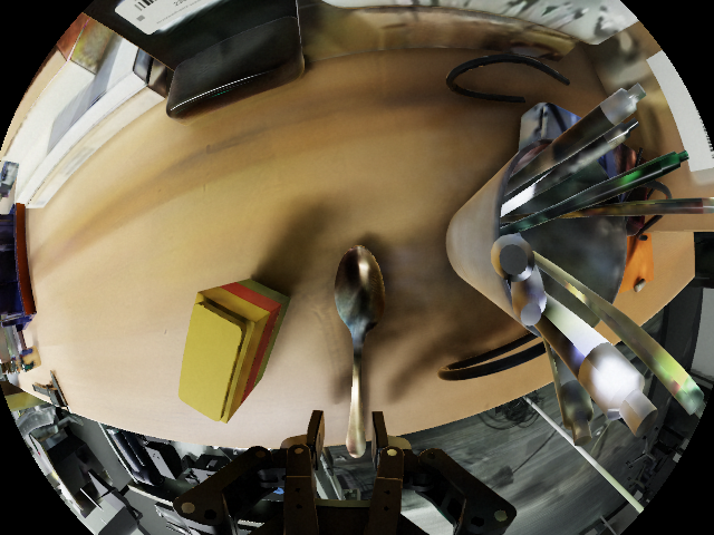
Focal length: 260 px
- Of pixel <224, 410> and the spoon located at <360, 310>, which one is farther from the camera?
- I'd go with the spoon located at <360, 310>.
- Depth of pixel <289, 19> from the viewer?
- Its depth is about 121 mm.
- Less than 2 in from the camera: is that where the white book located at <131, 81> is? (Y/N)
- N
